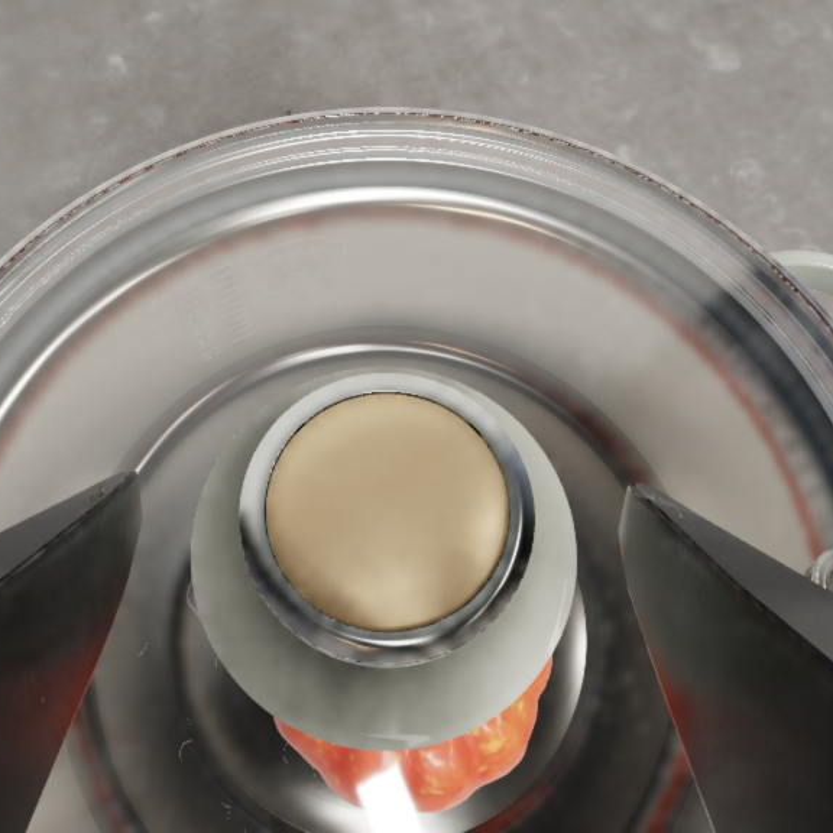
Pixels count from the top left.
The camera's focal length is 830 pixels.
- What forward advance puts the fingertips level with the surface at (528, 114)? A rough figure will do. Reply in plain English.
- Something like 29 cm.
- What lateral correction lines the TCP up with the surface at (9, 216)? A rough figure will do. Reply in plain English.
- 17 cm to the left, approximately.
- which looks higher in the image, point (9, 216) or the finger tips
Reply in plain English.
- Point (9, 216) is higher in the image.
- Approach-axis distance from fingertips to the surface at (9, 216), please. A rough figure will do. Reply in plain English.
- The surface at (9, 216): 25 cm.
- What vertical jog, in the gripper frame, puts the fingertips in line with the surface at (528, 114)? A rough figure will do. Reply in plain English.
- Should be 4 cm up.
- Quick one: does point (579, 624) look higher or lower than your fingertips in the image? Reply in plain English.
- Point (579, 624) is lower in the image.
